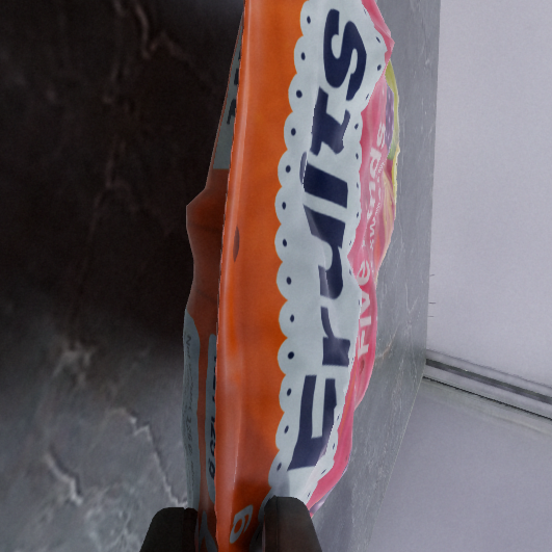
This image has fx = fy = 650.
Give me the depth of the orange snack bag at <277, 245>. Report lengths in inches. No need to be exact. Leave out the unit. 4
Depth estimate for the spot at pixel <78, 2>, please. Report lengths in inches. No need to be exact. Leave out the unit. 4
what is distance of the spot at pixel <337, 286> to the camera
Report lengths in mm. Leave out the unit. 111
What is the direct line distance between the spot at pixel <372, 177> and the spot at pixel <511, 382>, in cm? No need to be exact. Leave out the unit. 67
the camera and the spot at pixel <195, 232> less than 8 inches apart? yes
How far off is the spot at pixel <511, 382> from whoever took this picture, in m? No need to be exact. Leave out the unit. 0.74
